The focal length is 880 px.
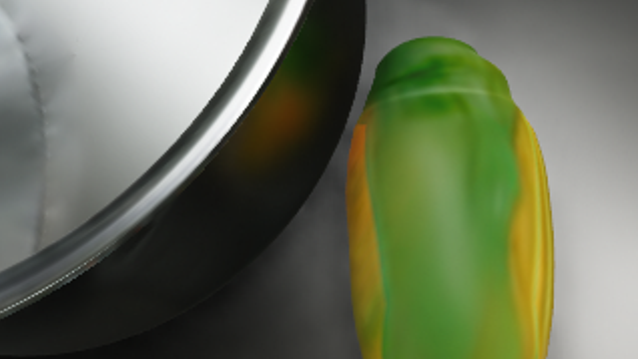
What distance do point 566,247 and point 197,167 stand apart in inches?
4.04

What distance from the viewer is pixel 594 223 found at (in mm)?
204

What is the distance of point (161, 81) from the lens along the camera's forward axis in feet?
0.771

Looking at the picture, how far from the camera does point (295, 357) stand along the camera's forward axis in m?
0.210

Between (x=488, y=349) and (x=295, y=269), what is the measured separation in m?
0.064

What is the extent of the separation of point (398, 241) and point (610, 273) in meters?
0.059

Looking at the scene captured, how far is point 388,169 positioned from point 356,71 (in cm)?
4.0

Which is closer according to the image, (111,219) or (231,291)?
(111,219)

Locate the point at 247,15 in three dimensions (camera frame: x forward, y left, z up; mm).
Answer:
(235, 19, 44)

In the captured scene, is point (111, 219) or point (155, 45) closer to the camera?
point (111, 219)

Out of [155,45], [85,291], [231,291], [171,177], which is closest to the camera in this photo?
[171,177]

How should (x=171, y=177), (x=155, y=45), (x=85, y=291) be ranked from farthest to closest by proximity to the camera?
1. (x=155, y=45)
2. (x=85, y=291)
3. (x=171, y=177)

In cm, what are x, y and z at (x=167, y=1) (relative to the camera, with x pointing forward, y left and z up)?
(24.2, 4.2, 4.9)

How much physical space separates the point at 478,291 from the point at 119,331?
8.4 centimetres

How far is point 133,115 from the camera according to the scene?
0.234m

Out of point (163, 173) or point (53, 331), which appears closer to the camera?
point (163, 173)

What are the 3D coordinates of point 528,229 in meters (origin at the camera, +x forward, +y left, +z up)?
(0.172, -0.041, -0.010)

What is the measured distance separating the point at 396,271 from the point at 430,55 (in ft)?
0.156

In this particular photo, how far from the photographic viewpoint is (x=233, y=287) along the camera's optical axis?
218 mm

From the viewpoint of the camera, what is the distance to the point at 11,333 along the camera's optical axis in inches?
6.93

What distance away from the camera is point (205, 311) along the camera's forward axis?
0.713 ft

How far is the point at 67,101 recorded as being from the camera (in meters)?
0.239

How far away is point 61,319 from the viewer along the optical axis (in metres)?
0.175
